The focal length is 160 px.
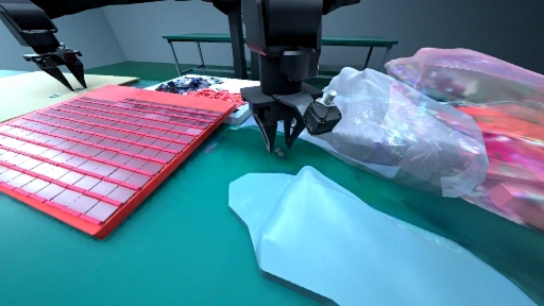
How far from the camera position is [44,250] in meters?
0.172

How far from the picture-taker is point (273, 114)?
0.203 meters

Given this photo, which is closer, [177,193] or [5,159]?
[177,193]

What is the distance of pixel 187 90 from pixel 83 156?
338mm

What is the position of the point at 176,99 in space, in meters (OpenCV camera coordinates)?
(-0.239, -0.135, 0.408)

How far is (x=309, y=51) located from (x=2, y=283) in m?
0.376

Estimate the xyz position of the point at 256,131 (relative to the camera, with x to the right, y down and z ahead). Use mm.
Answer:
(-34, -49, 362)

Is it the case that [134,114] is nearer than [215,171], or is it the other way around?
[215,171]

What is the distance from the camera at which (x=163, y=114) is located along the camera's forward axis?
344mm

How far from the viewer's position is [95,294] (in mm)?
145

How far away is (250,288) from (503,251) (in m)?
0.269

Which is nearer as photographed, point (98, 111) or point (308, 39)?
point (308, 39)

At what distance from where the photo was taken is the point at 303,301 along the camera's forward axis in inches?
5.59

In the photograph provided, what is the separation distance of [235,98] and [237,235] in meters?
0.361

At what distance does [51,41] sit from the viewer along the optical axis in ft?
1.432

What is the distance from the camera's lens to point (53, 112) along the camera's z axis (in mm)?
366

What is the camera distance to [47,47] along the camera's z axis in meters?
0.437
